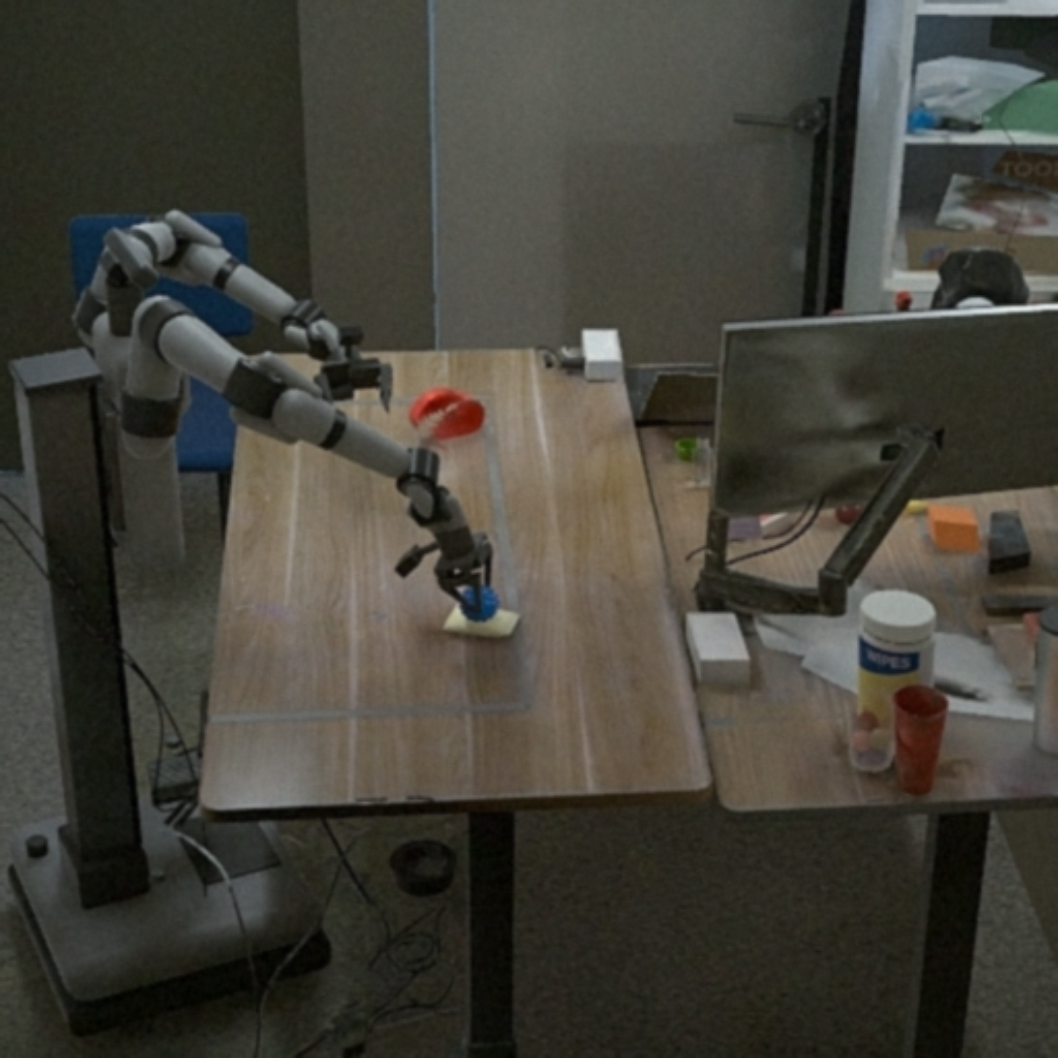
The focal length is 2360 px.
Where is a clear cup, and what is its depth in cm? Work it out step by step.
Location: (866, 757)
Endpoints: (870, 686), (870, 770)
Size in pixels = 770 - 686 = 84 px
True size ≈ 12.6 cm
Distance = focal length * true size / size in pixels = 2360 * 12.6 / 84 = 354.0 cm
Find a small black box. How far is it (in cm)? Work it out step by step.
Location: (1013, 536)
Endpoints: (987, 542), (1028, 542)
Size in pixels = 1028 - 987 = 41 px
True size ≈ 6.9 cm
Distance = focal length * true size / size in pixels = 2360 * 6.9 / 41 = 397.2 cm
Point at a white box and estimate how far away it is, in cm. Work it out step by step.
Location: (718, 633)
Endpoints: (690, 648), (745, 648)
Size in pixels = 745 - 690 = 55 px
True size ≈ 8.9 cm
Distance = focal length * true size / size in pixels = 2360 * 8.9 / 55 = 381.9 cm
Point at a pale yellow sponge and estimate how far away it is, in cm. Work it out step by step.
Location: (503, 618)
Endpoints: (448, 619), (514, 625)
Size in pixels = sqrt((514 - 448)^2 + (625 - 619)^2) = 66 px
True size ≈ 10.6 cm
Distance = focal length * true size / size in pixels = 2360 * 10.6 / 66 = 379.0 cm
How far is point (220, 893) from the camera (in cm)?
426.3
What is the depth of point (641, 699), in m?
3.59
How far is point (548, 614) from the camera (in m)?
3.81
